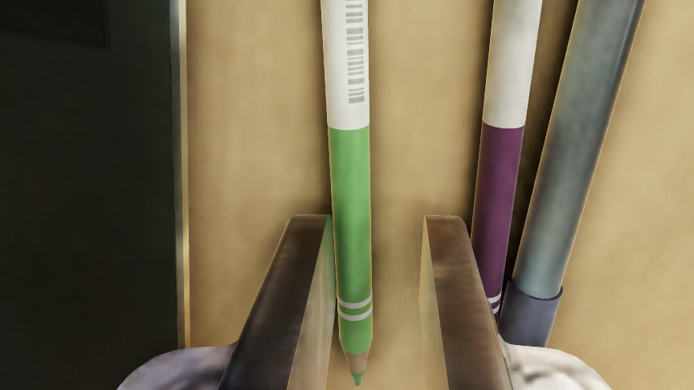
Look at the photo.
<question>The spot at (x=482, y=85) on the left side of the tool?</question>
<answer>nope</answer>
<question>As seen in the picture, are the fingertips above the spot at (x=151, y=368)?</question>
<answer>Yep.</answer>
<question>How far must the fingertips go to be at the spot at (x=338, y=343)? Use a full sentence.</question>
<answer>Distance from the claw tips to the spot at (x=338, y=343) is estimated at 31 mm.</answer>
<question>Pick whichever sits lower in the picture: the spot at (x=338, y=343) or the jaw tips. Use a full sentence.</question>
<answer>The spot at (x=338, y=343) is lower in the picture.</answer>
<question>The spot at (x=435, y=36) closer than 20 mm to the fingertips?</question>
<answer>nope</answer>
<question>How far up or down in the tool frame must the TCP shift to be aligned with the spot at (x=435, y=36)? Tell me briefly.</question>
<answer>You'd move 38 mm up.</answer>
